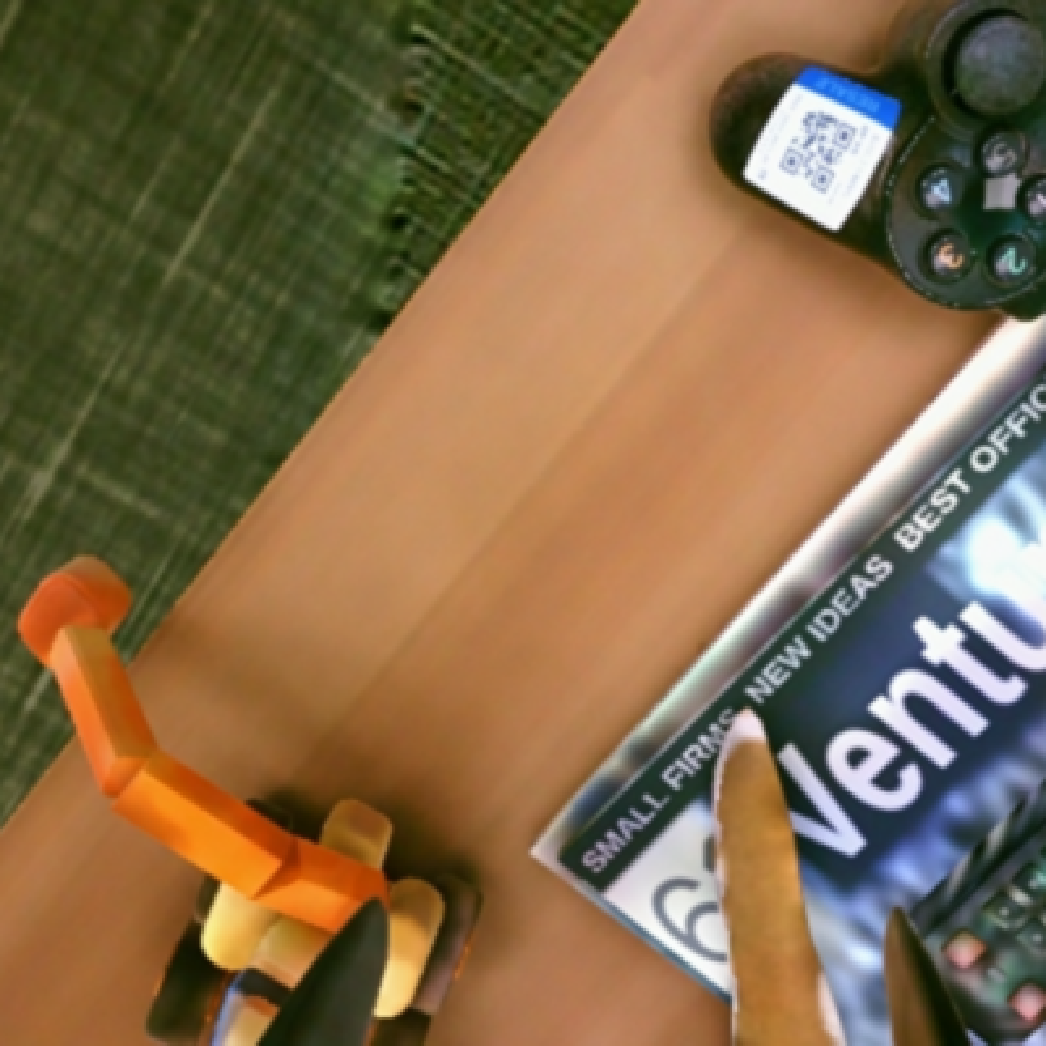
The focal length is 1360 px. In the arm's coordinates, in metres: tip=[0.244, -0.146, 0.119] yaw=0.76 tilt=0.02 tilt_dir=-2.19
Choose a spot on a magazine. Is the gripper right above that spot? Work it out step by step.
Magazine: at (1026, 346)
Where the gripper would land: (681, 503)
Gap right in the image ≈ 0.087 m
Gap up in the image ≈ 0.043 m
Image right, in the arm's axes = (cos(yaw), sin(yaw)) = (cos(0.76), sin(0.76)) = (0.725, 0.689)
Image up, in the arm's axes = (-sin(yaw), cos(yaw)) = (-0.689, 0.725)
Move = gap right · image right + gap up · image up = 0.087 · (0.725, 0.689) + 0.043 · (-0.689, 0.725) = (0.033, 0.091) m
New position = tip + move = (0.244, -0.146) + (0.033, 0.091) = (0.277, -0.055) m
Length of the move = √(0.033² + 0.091²) = 0.097 m
Lined up (within 0.02 m)? 0.097 ≥ 0.02, so no
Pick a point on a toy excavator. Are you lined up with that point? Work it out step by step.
Toy excavator: at (260, 882)
Where the gripper would land: (681, 503)
Gap right in the image ≈ -0.096 m
Gap up in the image ≈ -0.075 m
Image right, in the arm's axes = (cos(yaw), sin(yaw)) = (cos(0.76), sin(0.76)) = (0.725, 0.689)
Image up, in the arm's axes = (-sin(yaw), cos(yaw)) = (-0.689, 0.725)
Move = gap right · image right + gap up · image up = -0.096 · (0.725, 0.689) + (-0.075) · (-0.689, 0.725) = (-0.018, -0.121) m
New position = tip + move = (0.244, -0.146) + (-0.018, -0.121) = (0.226, -0.267) m
Length of the move = √((-0.018)² + (-0.121)²) = 0.122 m
Lined up (within 0.02 m)? 0.122 ≥ 0.02, so no
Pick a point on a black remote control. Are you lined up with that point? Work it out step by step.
Black remote control: at (1023, 955)
Where the gripper would land: (681, 503)
Gap right in the image ≈ 0.092 m
Gap up in the image ≈ -0.115 m
Image right, in the arm's axes = (cos(yaw), sin(yaw)) = (cos(0.76), sin(0.76)) = (0.725, 0.689)
Image up, in the arm's axes = (-sin(yaw), cos(yaw)) = (-0.689, 0.725)
Move = gap right · image right + gap up · image up = 0.092 · (0.725, 0.689) + (-0.115) · (-0.689, 0.725) = (0.146, -0.020) m
New position = tip + move = (0.244, -0.146) + (0.146, -0.020) = (0.390, -0.166) m
Length of the move = √(0.146² + (-0.020)²) = 0.147 m
Lined up (within 0.02 m)? 0.147 ≥ 0.02, so no
